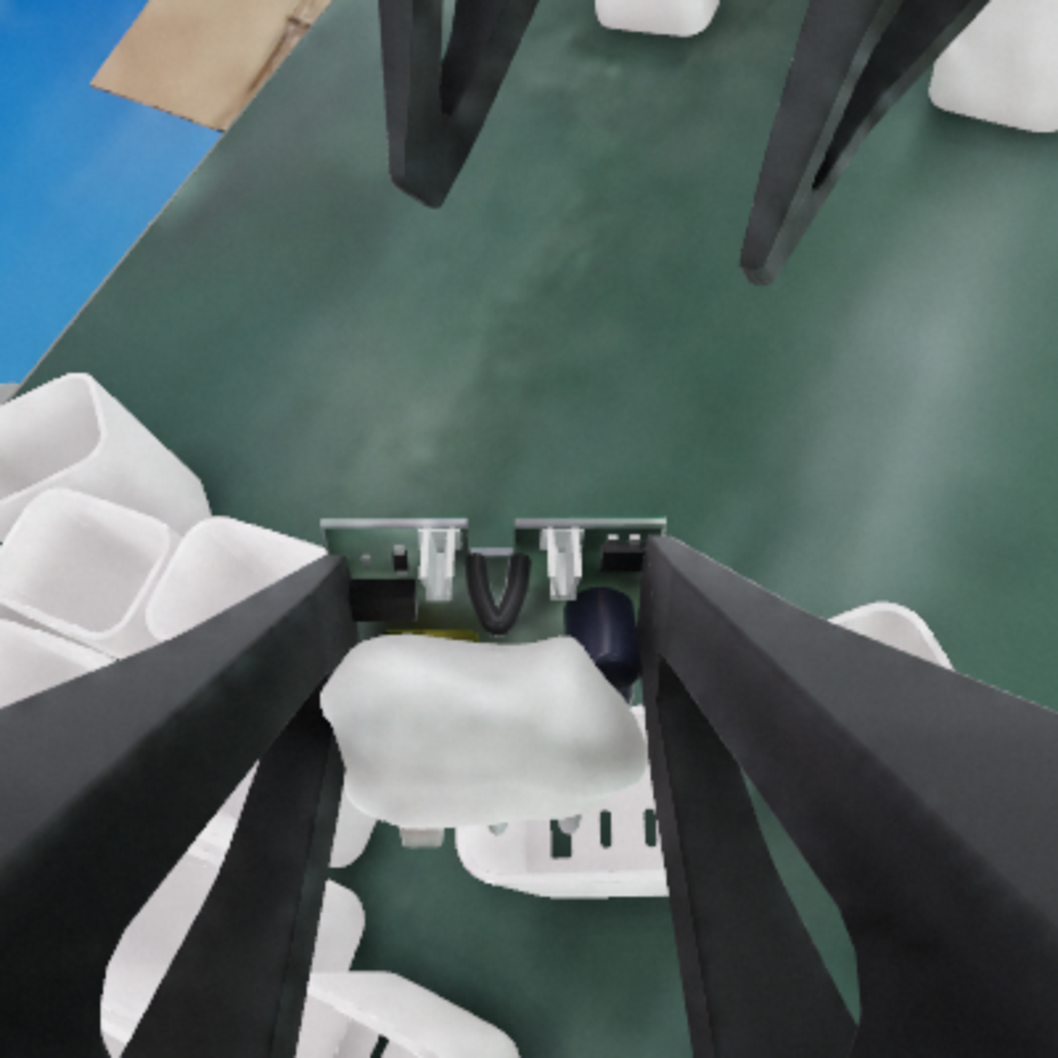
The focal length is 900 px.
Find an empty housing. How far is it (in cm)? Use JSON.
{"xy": [91, 548], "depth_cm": 23.2}
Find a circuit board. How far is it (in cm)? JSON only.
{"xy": [540, 704], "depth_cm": 8.9}
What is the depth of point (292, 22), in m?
1.001
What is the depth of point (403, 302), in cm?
28.8
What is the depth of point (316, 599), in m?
0.085
